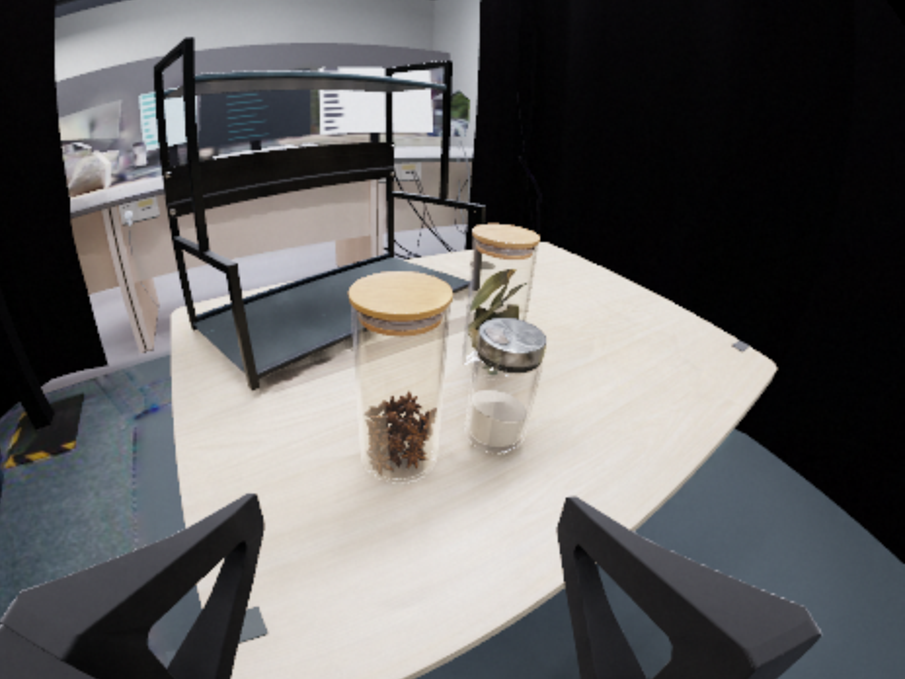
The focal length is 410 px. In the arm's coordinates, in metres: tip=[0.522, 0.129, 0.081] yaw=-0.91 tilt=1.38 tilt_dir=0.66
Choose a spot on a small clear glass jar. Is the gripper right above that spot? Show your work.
Small clear glass jar: pixel (490, 381)
Where the gripper would land: (403, 661)
Gap right in the image ~ 0.062 m
Gap up in the image ~ 0.187 m
Image right, in the arm's axes = (cos(yaw), sin(yaw)) = (cos(-0.91), sin(-0.91)) = (0.614, -0.790)
Image up, in the arm's axes = (-sin(yaw), cos(yaw)) = (0.790, 0.614)
Move = gap right * image right + gap up * image up = 0.062 * (0.614, -0.790) + 0.187 * (0.790, 0.614) = (0.186, 0.066) m
Target = tip + move = (0.522, 0.129) + (0.186, 0.066) = (0.708, 0.195) m
Distance to move = sqrt(0.186**2 + 0.066**2) = 0.197 m
Lined up (within 0.02 m)? 0.197 >= 0.02, so no
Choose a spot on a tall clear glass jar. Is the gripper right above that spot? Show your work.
Tall clear glass jar: pixel (387, 363)
Where the gripper would land: (403, 661)
Gap right in the image ~ -0.015 m
Gap up in the image ~ 0.146 m
Image right, in the arm's axes = (cos(yaw), sin(yaw)) = (cos(-0.91), sin(-0.91)) = (0.614, -0.790)
Image up, in the arm's axes = (-sin(yaw), cos(yaw)) = (0.790, 0.614)
Move = gap right * image right + gap up * image up = -0.015 * (0.614, -0.790) + 0.146 * (0.790, 0.614) = (0.106, 0.101) m
Target = tip + move = (0.522, 0.129) + (0.106, 0.101) = (0.628, 0.230) m
Distance to move = sqrt(0.106**2 + 0.101**2) = 0.146 m
Lined up (within 0.02 m)? 0.146 >= 0.02, so no
